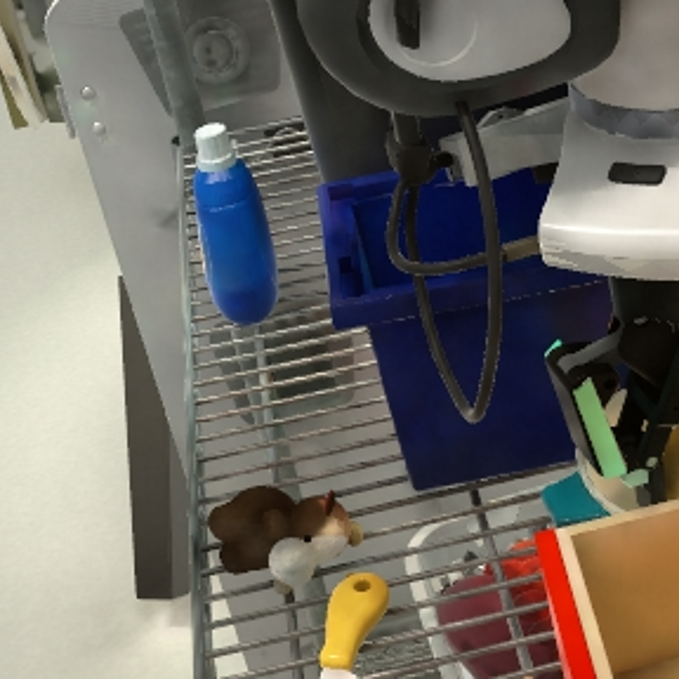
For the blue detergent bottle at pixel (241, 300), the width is 4.5cm.
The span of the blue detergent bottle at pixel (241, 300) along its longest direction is 10.2cm.
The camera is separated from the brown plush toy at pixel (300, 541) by 70.1cm.
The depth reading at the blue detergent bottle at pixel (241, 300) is 91.1cm.
